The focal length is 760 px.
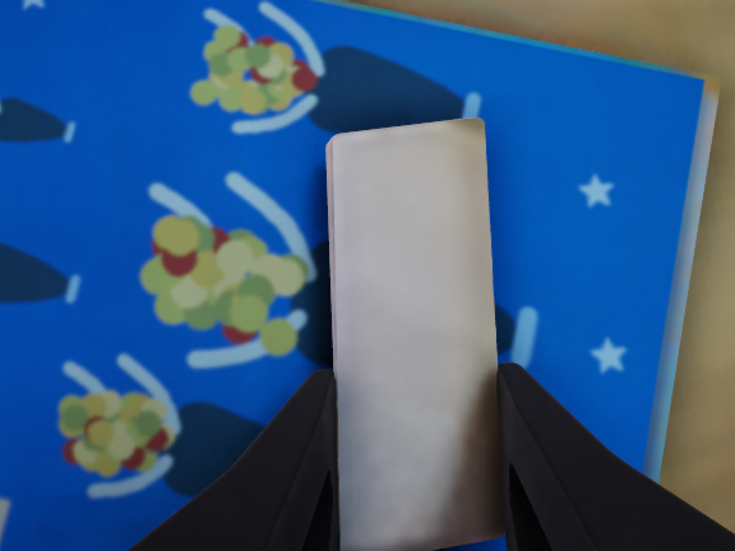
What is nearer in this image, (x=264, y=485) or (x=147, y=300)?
(x=264, y=485)

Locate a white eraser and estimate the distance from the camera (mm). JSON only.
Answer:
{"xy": [420, 191], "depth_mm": 118}

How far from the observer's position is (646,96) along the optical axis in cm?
13.7

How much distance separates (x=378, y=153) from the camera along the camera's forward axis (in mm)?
119

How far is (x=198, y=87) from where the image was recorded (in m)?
0.143

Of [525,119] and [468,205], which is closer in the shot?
[468,205]

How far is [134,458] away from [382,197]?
62mm

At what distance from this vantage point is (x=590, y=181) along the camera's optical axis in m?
0.135

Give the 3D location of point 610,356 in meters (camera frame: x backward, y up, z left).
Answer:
(-0.130, -0.014, -0.042)

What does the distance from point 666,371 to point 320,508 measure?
0.065 m

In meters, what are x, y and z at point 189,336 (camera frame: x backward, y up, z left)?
(-0.135, -0.011, 0.031)

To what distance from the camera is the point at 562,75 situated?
139 millimetres

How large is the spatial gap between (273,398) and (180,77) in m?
0.062

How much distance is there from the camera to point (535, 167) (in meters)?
0.136

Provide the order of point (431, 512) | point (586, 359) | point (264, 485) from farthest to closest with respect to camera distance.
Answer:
point (586, 359)
point (431, 512)
point (264, 485)

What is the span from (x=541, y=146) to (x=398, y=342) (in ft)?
0.160

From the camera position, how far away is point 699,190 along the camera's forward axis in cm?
13.4

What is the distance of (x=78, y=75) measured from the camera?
5.69 inches
